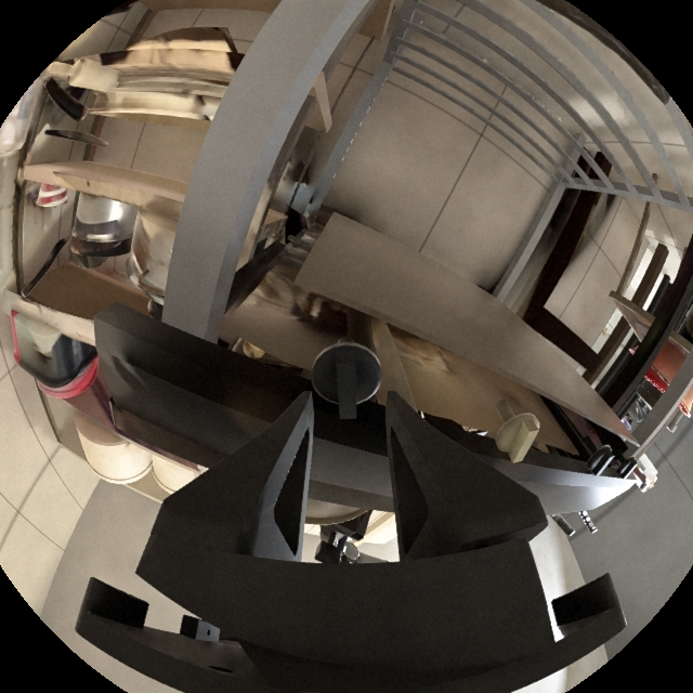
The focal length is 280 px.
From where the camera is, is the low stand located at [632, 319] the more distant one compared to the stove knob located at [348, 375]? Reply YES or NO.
YES.
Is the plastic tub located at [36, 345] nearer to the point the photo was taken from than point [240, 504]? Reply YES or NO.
NO.
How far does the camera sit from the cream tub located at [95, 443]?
Roughly 64.9 centimeters from the viewpoint.
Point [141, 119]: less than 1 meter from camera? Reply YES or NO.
YES.
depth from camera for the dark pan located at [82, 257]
About 48.5 centimeters from the camera.
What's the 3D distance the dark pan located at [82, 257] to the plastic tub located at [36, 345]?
Around 30.3 centimeters.
